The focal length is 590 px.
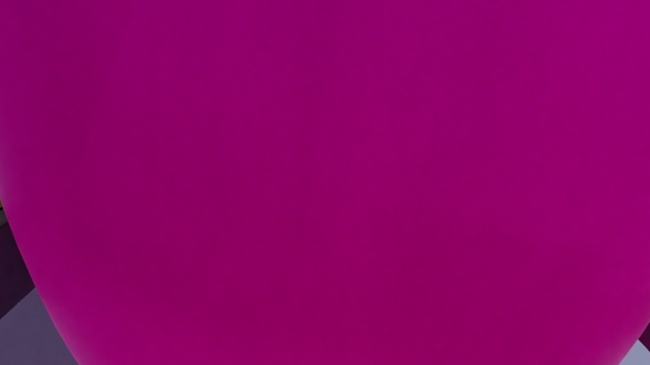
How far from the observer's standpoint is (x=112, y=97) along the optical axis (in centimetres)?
3.4

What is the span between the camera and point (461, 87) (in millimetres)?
31

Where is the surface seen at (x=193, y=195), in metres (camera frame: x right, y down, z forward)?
(-0.008, 0.001, 0.035)

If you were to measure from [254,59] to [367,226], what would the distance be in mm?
11

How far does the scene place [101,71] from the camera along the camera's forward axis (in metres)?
0.033

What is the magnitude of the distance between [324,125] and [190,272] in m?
0.014

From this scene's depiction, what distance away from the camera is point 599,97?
0.106ft

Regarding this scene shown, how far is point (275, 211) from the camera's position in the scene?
0.034 meters

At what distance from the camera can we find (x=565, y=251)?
0.037 metres

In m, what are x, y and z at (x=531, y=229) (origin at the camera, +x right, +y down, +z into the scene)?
(0.012, 0.003, 0.036)

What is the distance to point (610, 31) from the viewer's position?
0.031 meters

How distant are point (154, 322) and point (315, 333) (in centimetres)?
1.2

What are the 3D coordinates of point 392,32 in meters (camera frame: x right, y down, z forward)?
(0.003, -0.007, 0.029)

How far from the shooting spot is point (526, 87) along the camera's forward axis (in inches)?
1.22

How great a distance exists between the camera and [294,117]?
0.031 meters
